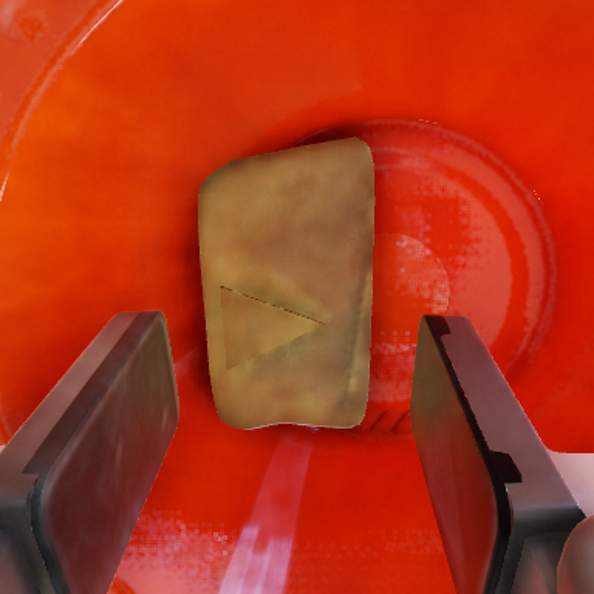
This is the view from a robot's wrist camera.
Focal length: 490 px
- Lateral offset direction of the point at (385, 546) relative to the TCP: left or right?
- right
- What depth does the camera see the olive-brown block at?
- ~3.9 inches
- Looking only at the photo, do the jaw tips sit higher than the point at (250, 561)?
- yes
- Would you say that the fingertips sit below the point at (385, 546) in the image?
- no
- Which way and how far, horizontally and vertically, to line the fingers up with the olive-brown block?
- left by 0.3 inches, up by 0.5 inches
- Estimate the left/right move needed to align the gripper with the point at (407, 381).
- right by 1.0 inches
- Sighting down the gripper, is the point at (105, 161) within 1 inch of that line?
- no
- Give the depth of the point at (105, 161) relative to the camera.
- ~2.8 inches
